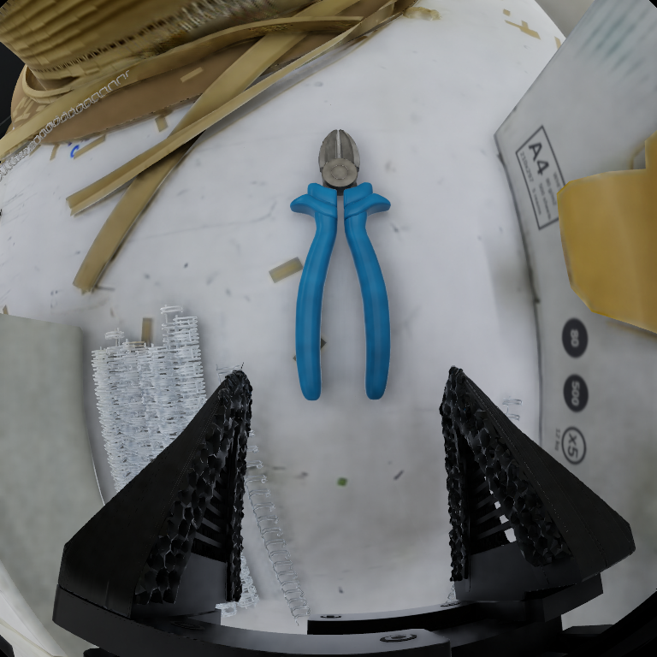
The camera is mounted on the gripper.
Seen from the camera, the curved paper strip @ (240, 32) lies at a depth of 14.8 centimetres.
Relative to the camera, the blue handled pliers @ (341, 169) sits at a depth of 14.8 centimetres.
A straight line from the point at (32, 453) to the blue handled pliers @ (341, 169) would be 21.8 centimetres long.
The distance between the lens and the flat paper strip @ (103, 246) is 15.9 centimetres.
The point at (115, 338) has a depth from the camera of 15.6 centimetres.
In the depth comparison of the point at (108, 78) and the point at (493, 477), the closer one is the point at (493, 477).
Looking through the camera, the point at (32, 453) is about 10.1 centimetres away.
